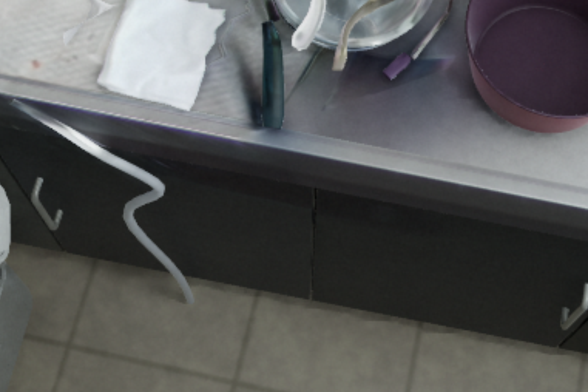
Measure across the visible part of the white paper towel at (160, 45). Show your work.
True span: about 11.0 cm
Opposite edges: (115, 29), (204, 61)
Span in pixels = sqrt((204 - 115)^2 + (61 - 29)^2) = 95 px
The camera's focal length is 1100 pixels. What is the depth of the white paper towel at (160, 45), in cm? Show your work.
Depth = focal length * true span / span in pixels = 1100 * 11.0 / 95 = 127.4 cm
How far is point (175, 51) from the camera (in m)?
1.258
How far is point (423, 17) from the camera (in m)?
1.304
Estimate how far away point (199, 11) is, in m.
1.282
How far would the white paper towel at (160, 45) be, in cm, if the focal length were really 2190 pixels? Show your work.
Depth = focal length * true span / span in pixels = 2190 * 11.0 / 95 = 253.6 cm
